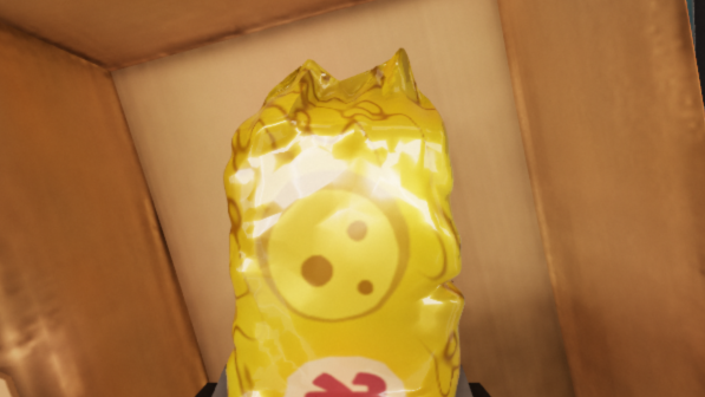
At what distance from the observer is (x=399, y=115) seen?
8.8 cm

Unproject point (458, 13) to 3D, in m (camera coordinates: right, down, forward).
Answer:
(0.066, -0.114, 0.213)

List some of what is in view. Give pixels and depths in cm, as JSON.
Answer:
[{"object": "yellow snack bag", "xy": [358, 207], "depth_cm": 8.5}]

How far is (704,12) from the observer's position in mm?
242

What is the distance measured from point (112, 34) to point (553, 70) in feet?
0.757

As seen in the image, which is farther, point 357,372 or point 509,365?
point 509,365

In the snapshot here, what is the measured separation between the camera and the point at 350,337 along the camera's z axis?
0.087 metres

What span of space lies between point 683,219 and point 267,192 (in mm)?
151

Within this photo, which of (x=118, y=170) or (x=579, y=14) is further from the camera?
(x=118, y=170)

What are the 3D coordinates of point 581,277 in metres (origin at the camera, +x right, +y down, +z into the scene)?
(0.130, 0.044, 0.194)

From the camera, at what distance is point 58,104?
178mm

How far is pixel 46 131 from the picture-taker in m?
0.168

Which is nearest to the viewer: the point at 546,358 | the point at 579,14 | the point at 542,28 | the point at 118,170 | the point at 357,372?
the point at 357,372

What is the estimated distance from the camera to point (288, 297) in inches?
3.39

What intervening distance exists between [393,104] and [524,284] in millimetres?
188

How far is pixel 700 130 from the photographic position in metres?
0.115

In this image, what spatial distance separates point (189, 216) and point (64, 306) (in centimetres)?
8.4

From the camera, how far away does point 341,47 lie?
21.6 cm
